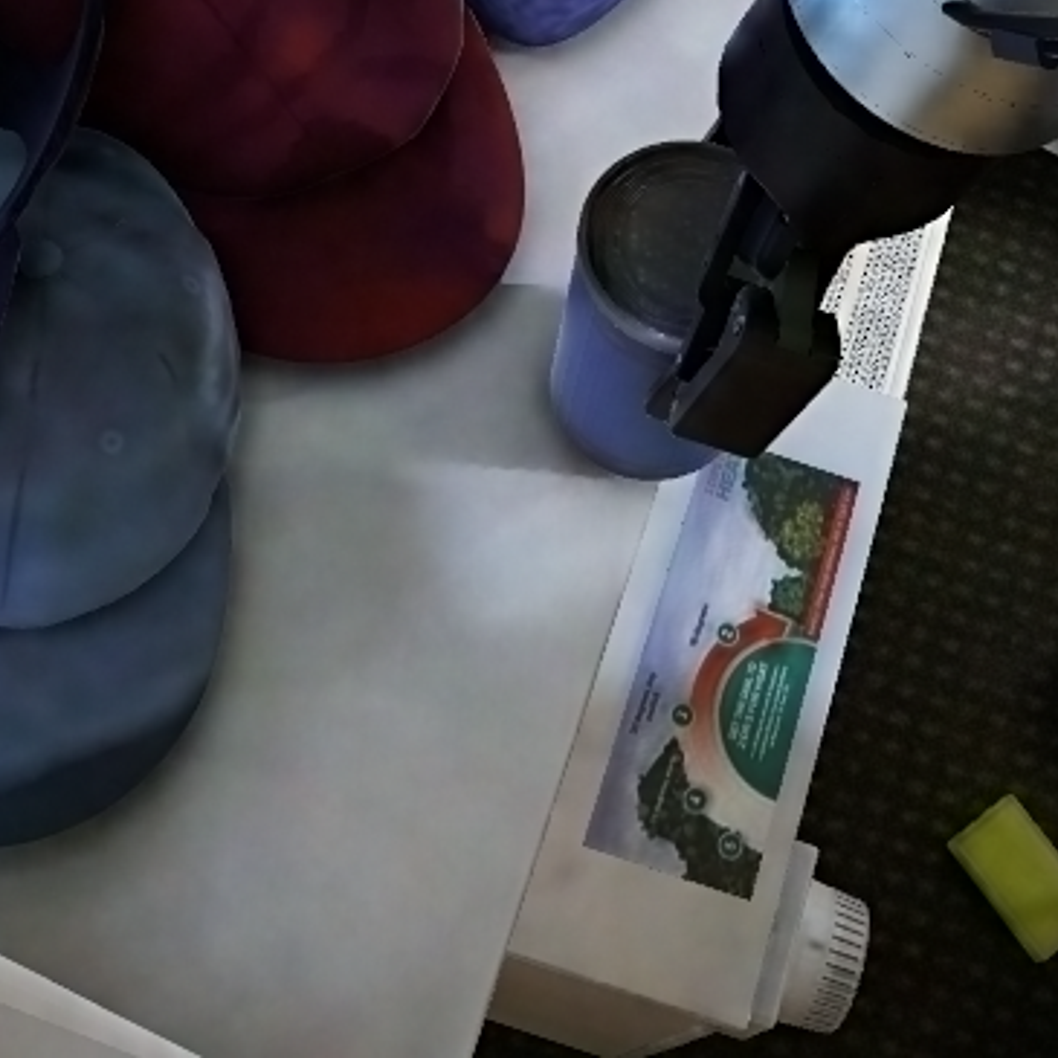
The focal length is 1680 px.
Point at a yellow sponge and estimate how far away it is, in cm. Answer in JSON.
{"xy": [1015, 876], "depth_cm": 133.5}
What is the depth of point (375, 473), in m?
0.599
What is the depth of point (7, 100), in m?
0.590
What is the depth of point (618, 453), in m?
0.595
